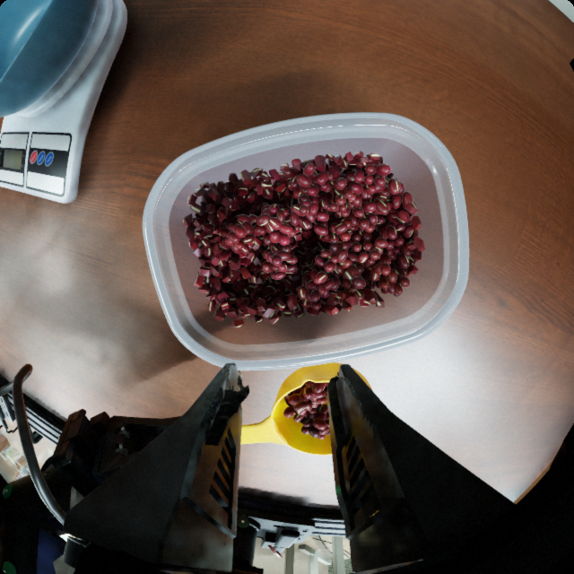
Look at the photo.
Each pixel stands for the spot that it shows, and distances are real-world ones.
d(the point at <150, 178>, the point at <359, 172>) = 15.5 centimeters
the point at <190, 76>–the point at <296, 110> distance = 9.0 centimeters
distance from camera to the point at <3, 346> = 25.3 centimeters
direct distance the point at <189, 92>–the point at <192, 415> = 21.4 centimeters
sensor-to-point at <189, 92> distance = 16.6 centimeters
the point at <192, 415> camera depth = 6.4 centimeters
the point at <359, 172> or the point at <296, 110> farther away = the point at <296, 110>
